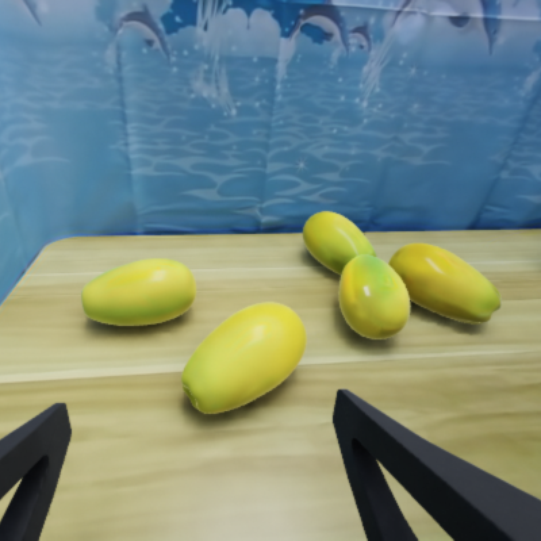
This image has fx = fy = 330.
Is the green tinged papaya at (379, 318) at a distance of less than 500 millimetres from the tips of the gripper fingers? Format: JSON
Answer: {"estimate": true}
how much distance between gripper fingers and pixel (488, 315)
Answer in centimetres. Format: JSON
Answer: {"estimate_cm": 35.7}
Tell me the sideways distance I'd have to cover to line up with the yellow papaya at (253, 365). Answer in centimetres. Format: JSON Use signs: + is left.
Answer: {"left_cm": -3.2}
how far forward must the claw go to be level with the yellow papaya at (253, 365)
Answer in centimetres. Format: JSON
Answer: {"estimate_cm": 10.9}
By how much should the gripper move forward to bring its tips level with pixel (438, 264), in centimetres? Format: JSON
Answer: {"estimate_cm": 22.8}
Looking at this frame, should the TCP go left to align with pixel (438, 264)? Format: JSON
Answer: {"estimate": false}
